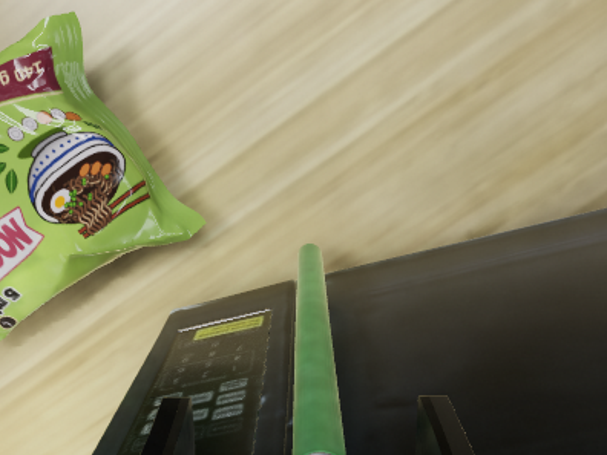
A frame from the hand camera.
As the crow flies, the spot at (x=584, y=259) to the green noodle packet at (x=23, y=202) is 30.6 cm.
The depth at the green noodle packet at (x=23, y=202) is 32.3 cm.
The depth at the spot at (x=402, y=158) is 37.3 cm.
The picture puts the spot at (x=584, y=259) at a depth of 30.1 cm.
